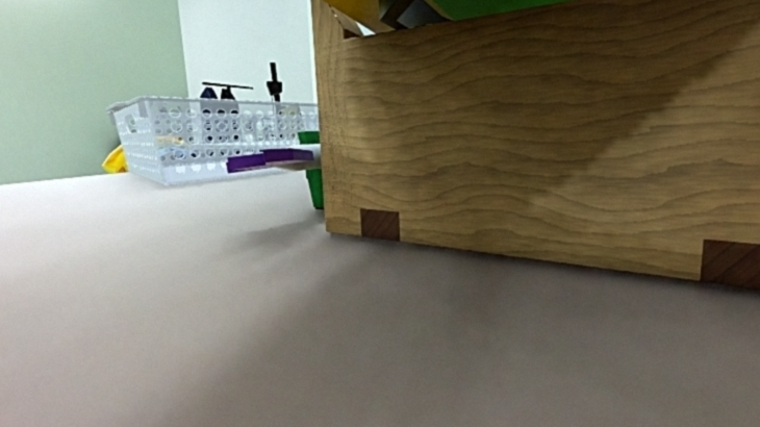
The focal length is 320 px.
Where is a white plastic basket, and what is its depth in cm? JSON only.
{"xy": [146, 145], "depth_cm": 29.4}
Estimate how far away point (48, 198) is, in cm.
24.4
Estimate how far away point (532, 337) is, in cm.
6.6
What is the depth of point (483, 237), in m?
0.11
